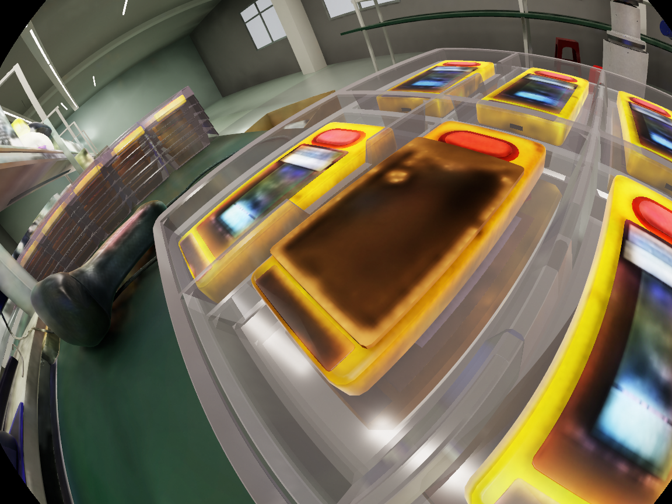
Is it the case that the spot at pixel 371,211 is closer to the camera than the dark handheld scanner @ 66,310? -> Yes.
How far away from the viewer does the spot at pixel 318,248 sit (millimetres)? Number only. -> 90
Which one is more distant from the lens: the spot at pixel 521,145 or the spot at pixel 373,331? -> spot at pixel 521,145
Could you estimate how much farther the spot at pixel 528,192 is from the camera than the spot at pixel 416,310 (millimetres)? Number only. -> 23
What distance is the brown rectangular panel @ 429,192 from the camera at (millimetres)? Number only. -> 90
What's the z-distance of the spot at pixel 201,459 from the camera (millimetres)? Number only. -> 84
